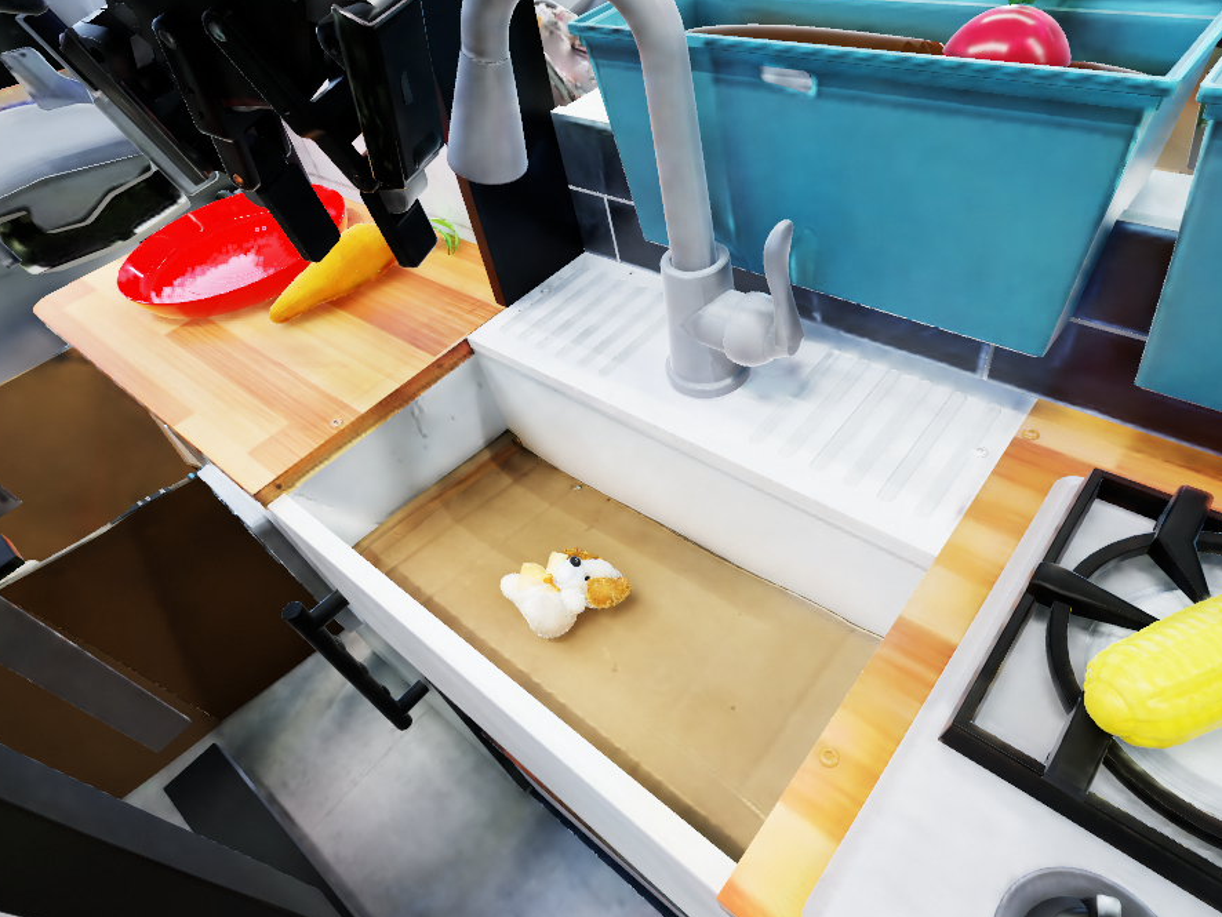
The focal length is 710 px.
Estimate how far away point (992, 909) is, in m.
0.208
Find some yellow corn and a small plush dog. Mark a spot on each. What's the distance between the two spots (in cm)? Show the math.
Yellow corn: pixel (1170, 697), depth ~ 19.5 cm
Small plush dog: pixel (541, 599), depth ~ 38.6 cm
Offset across the image ~ 20.7 cm
Depth offset = 38.6 - 19.5 = 19.1 cm
Distance = sqrt(offset across the image**2 + depth offset**2) = sqrt(20.7**2 + 19.1**2) = 28.2 cm
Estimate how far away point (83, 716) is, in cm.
78.9
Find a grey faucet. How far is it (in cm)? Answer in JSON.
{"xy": [484, 116], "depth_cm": 31.4}
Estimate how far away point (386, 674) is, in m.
0.964
